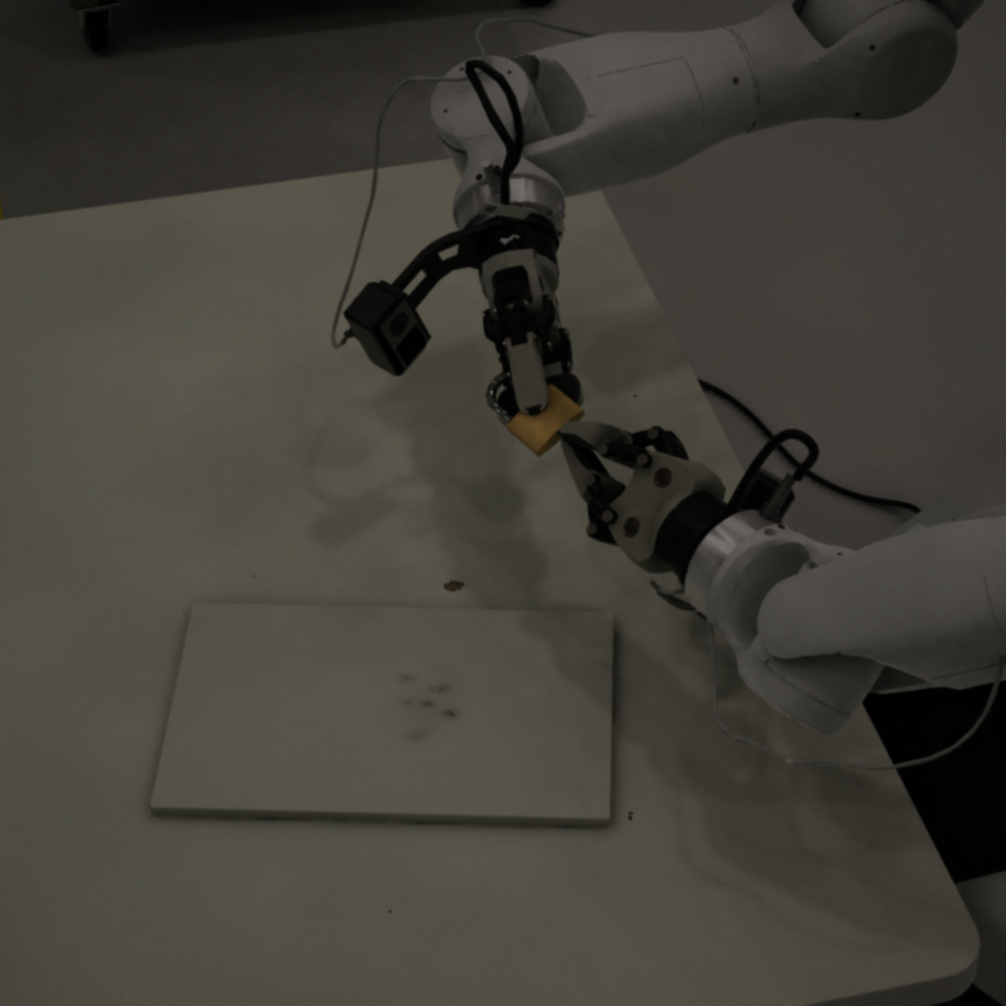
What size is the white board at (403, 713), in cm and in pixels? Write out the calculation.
Physical size ≈ 29.9 cm
Opposite edges: (171, 708), (612, 719)
Apparent size = √((612 − 171)² + (719 − 708)²) = 441 px
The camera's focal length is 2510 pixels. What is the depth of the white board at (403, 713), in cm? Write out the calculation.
Distance = focal length × physical size / apparent size = 2510 × 29.9 / 441 = 170.2 cm
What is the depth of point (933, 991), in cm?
153.4
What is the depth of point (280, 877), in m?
1.596
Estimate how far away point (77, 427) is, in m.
1.961
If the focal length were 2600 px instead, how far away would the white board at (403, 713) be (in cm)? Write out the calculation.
Distance = focal length × physical size / apparent size = 2600 × 29.9 / 441 = 176.3 cm
